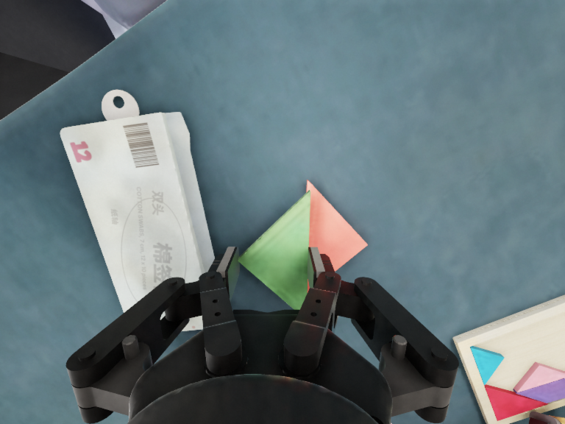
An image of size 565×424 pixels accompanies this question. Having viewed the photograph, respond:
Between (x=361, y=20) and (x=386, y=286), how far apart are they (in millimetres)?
199

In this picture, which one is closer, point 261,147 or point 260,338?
point 260,338

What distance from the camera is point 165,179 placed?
18.7cm

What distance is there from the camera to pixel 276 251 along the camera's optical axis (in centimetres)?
18.1

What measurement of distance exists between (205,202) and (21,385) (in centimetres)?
26.8

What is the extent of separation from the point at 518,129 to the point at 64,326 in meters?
0.403

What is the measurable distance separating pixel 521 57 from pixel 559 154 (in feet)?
0.255

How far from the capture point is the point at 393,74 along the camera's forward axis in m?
0.177

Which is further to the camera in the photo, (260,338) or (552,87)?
(552,87)

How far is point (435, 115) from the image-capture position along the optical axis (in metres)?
0.184

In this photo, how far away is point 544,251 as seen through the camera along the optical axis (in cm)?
21.4

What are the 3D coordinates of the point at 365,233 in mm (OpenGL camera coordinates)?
(67, -17, -210)

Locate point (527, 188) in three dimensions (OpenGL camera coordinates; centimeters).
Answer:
(18.7, 1.8, -19.9)

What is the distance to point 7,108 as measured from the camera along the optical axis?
1.075ft

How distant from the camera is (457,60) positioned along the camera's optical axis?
174 mm

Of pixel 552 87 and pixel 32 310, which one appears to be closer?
pixel 552 87

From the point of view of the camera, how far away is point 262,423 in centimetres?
4.6
